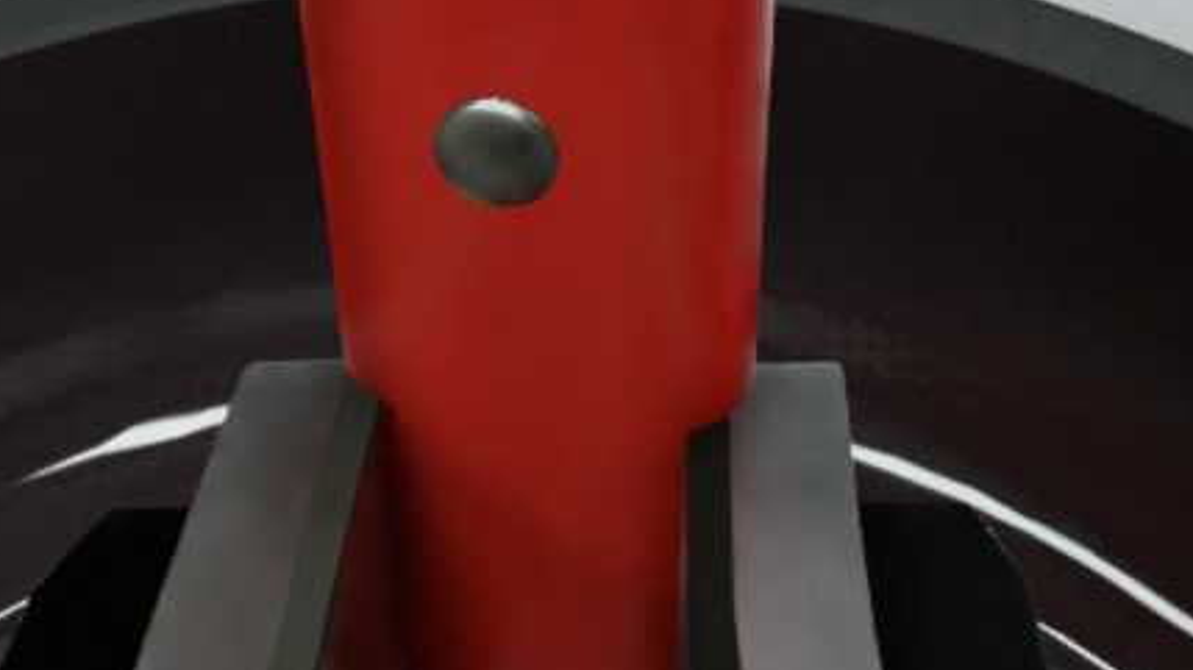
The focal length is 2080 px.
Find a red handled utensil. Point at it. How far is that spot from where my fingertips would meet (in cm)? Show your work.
Where the fingertips would meet: at (559, 517), depth ≈ 9.7 cm
Red handled utensil: at (529, 215), depth ≈ 8.0 cm
Forward = object depth − fingertip depth = 8.0 − 9.7 = -1.7 cm
Right of the fingertips ≈ 0.0 cm
Down from the fingertips ≈ -1.5 cm
Straight-line distance = √(forward² + right² + down²) = √((-1.7)² + 0.0² + (-1.5)²) = 2.3 cm
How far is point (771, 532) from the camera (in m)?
0.080
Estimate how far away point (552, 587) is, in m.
0.090
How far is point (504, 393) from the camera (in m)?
0.085
